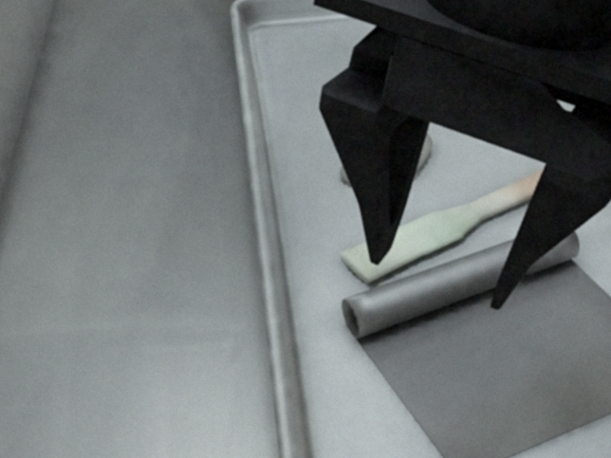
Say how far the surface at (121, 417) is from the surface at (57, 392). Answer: 0.045 metres
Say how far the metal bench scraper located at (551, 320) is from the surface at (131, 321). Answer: 0.255 metres
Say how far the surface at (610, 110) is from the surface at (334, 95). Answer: 0.085 metres
